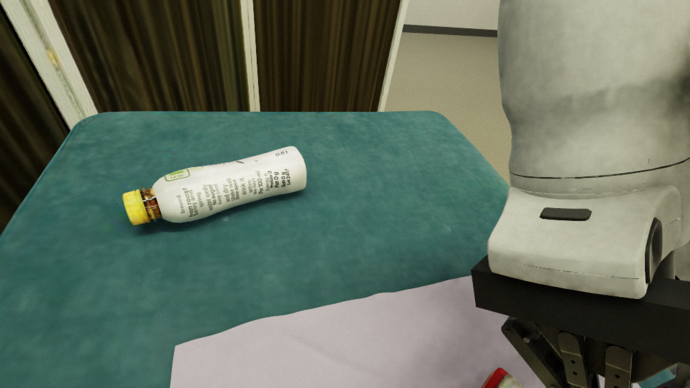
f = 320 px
1. What's the depth to the white bottle at 204,182?
388 mm
2. What's the depth to the surface at 661,355?
136 mm
3. What's the depth to the red flat box at 488,383?
262 mm
4. What's the depth to the surface at 553,368?
254 mm
